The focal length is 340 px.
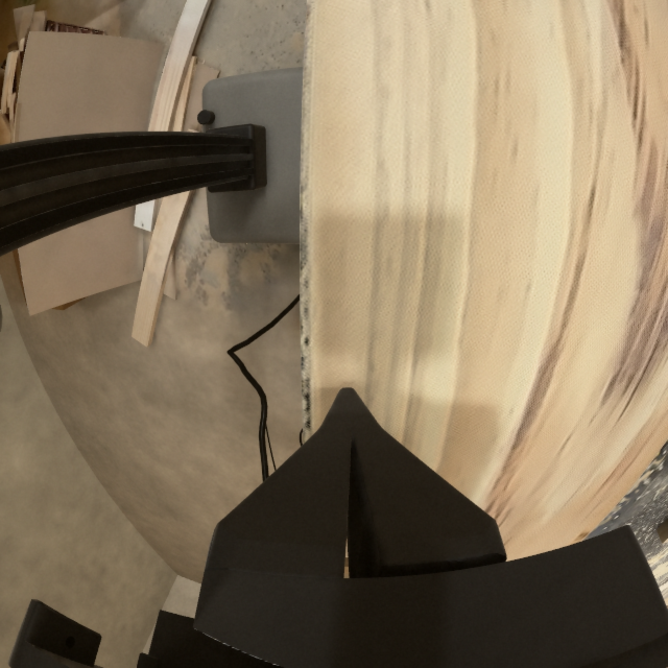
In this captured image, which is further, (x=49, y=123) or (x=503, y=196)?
(x=49, y=123)

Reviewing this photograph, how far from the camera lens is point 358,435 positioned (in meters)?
0.07

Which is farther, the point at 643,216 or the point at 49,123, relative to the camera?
the point at 49,123

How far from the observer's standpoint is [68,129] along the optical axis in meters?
0.66

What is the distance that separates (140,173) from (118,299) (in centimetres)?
115.0

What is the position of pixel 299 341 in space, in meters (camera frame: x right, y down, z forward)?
(-0.126, 0.028, 1.219)

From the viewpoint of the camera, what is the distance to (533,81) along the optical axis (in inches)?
2.46

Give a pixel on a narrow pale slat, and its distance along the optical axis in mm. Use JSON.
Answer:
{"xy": [187, 28], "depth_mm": 679}

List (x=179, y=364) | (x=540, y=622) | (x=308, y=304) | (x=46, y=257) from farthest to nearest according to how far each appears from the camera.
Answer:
(x=179, y=364) > (x=46, y=257) > (x=308, y=304) > (x=540, y=622)

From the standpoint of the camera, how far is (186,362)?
1.38m

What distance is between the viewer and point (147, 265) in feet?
3.68

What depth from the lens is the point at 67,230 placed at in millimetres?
828

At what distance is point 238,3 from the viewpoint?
66.4cm

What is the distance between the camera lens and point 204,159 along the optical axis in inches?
19.09

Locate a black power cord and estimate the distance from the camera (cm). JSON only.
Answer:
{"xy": [251, 378], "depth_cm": 39.7}

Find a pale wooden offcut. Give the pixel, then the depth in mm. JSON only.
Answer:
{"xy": [175, 205], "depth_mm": 991}

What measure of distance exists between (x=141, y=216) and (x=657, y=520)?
4.642 ft

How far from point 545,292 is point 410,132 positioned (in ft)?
0.20

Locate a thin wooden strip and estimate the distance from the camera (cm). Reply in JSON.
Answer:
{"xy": [191, 75], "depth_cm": 78.3}

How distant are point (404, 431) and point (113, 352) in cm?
174.1

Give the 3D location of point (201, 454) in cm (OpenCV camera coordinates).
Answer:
(-72.8, 66.5, 169.6)
